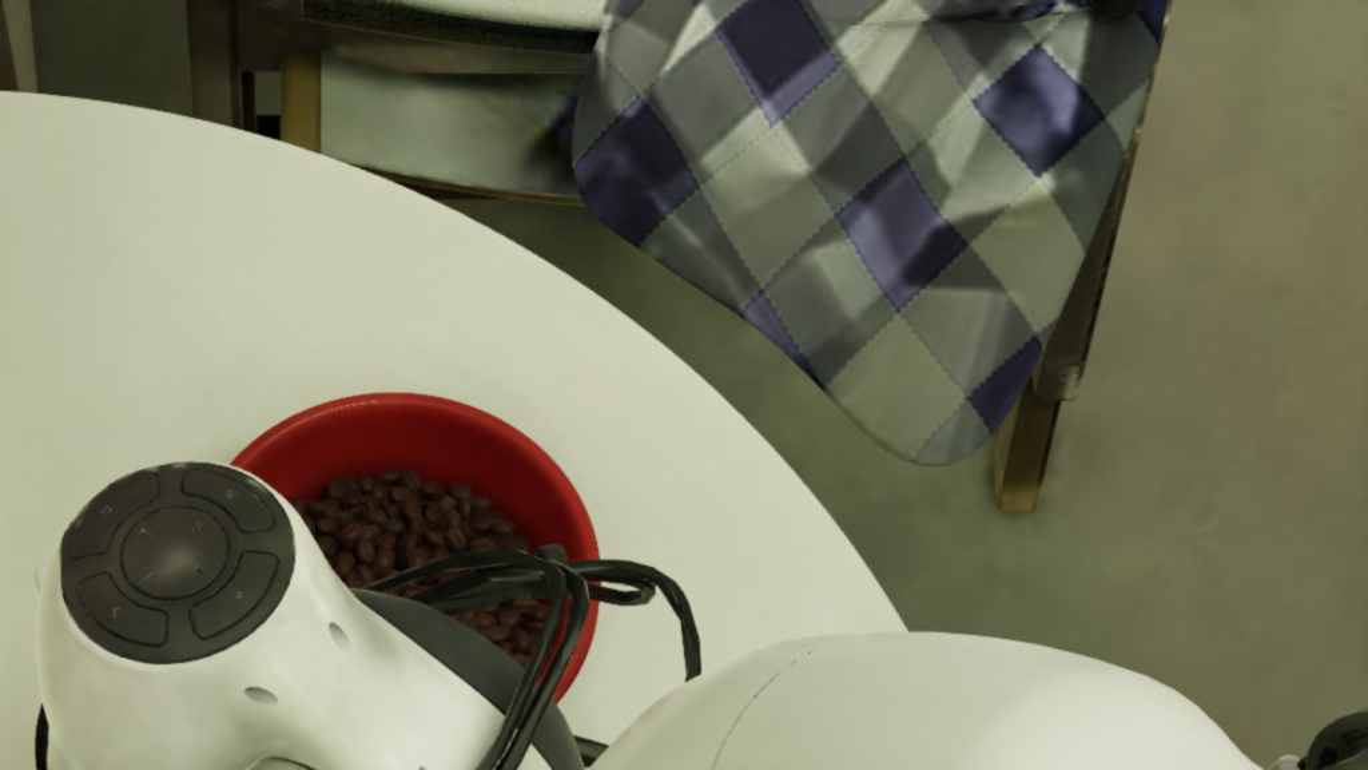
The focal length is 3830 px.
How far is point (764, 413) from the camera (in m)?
2.506
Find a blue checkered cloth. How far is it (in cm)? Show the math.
Pixel: (945, 250)
Edge pixels: (616, 233), (1094, 233)
Size in pixels = 1094 - 616 = 478 px
Physical size ≈ 24.1 cm
Distance from the camera = focal length * physical size / size in pixels = 3830 * 24.1 / 478 = 193.1 cm
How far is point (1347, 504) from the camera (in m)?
2.504
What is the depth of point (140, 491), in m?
1.113
